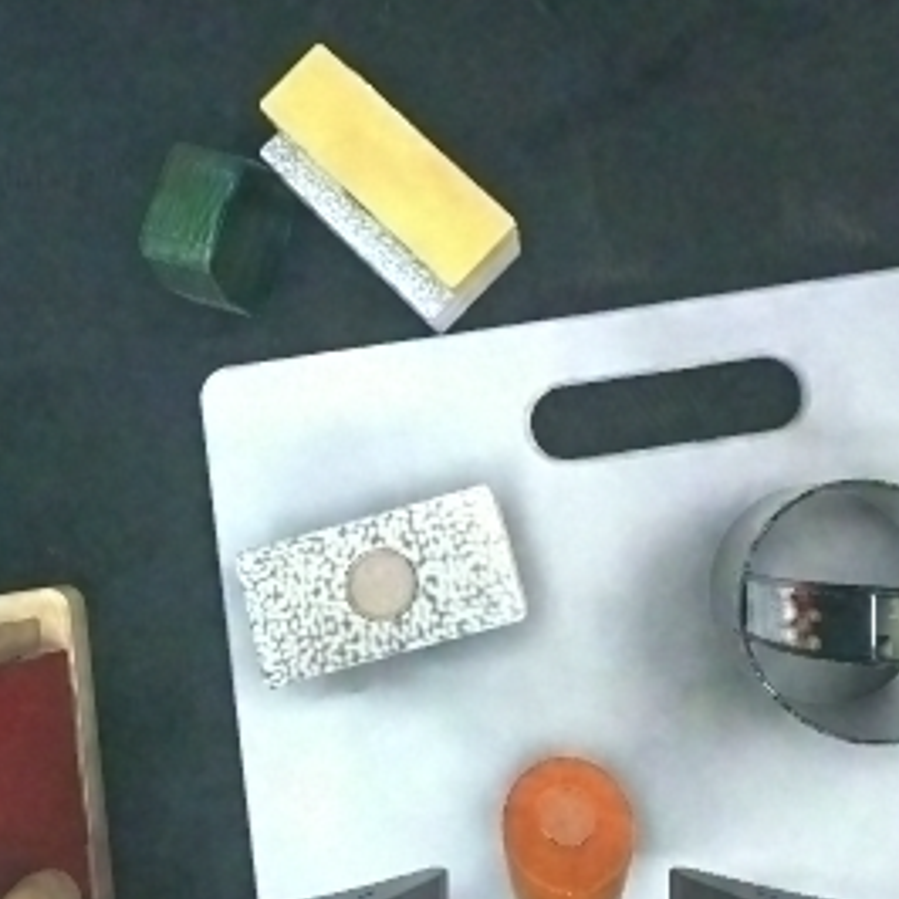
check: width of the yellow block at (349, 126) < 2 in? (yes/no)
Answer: Yes.
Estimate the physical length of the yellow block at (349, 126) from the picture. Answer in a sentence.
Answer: My estimate is 3.0 in.
